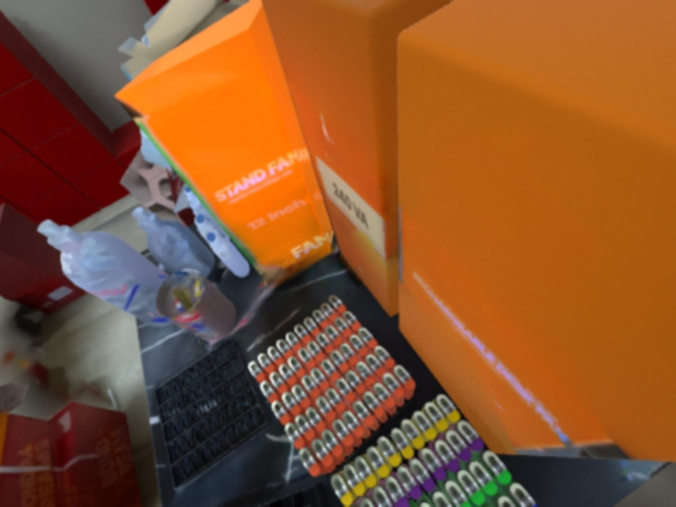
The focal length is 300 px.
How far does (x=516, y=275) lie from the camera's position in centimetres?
12.1

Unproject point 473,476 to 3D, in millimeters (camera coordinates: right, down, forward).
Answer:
(98, 166, 234)

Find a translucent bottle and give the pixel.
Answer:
[176,241]

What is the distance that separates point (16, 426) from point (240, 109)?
44.12 inches

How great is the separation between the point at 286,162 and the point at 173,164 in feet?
0.351

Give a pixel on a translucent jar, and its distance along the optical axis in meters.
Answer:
(196, 295), 0.358 meters

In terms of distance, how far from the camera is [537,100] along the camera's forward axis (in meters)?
0.077

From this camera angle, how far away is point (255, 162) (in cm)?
28.6

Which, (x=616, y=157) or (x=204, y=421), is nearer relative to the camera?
(x=616, y=157)

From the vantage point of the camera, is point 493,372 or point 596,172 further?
point 493,372

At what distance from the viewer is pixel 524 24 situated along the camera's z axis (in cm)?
9.0

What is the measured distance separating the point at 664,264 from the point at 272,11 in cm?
22.6

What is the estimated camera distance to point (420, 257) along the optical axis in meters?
0.192

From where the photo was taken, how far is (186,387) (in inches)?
14.57

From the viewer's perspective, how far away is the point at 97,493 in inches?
32.60

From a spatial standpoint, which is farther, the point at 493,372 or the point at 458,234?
the point at 493,372

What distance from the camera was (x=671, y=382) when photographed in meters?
0.090

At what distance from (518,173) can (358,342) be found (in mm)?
236

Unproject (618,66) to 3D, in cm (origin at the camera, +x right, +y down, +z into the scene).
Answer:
(6.1, -4.1, 7.3)
